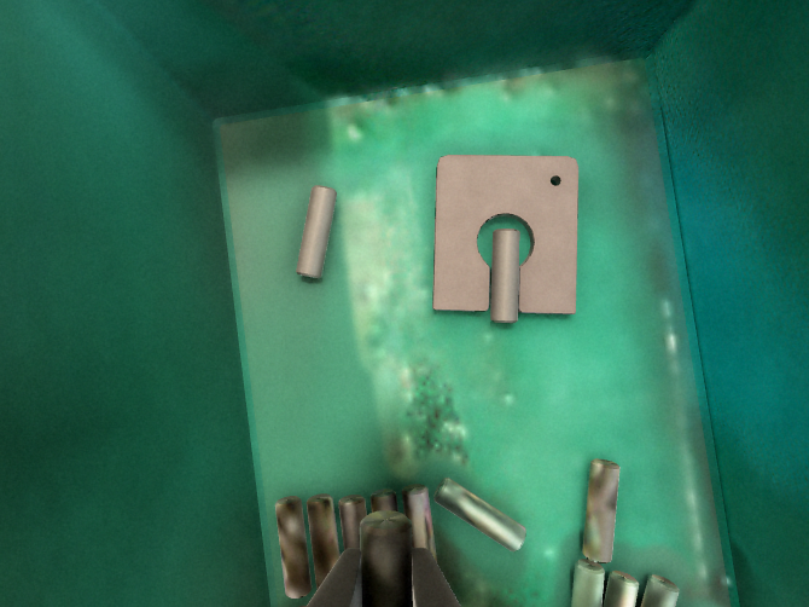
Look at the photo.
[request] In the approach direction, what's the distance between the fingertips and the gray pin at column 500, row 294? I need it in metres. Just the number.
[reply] 0.097
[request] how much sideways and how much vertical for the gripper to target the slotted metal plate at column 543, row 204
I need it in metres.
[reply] right: 0.053, up: 0.056
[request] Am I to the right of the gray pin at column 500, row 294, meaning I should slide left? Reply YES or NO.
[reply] NO
